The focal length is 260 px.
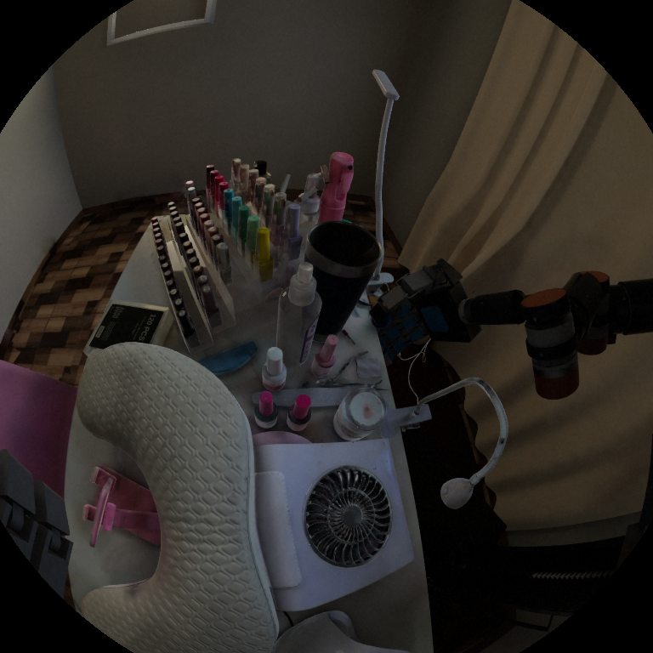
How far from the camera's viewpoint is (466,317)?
1.217ft

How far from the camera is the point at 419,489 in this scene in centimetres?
63.6

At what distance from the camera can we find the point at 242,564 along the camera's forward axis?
0.127 meters

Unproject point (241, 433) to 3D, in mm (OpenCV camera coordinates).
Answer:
(-69, 86, 190)

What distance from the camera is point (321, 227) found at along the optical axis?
31.3 cm

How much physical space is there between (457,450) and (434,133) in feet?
6.234

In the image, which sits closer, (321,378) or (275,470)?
(275,470)

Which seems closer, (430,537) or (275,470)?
(275,470)

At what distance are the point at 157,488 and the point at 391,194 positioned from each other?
230.1 centimetres

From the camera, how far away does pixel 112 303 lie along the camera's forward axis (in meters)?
0.336

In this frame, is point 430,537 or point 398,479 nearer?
point 398,479

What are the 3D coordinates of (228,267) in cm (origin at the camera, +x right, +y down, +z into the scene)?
(-13.8, -8.3, 34.4)

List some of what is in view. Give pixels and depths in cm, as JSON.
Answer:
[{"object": "lilac gel polish", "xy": [288, 240], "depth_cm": 32.0}, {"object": "pink phone holder", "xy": [117, 503], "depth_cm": 19.6}, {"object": "clear pump bottle", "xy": [290, 322], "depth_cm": 28.9}, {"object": "white nail dust collector", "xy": [301, 494], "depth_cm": 19.6}, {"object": "white arm cushion", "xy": [201, 549], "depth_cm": 12.6}, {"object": "clamp lamp", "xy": [377, 283], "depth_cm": 49.0}]

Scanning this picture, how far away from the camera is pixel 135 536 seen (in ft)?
0.607

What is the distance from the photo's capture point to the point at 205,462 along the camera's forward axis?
0.538 feet

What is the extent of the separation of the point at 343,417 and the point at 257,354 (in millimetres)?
166

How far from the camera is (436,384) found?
1.299 m

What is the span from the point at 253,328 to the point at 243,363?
6.7 cm
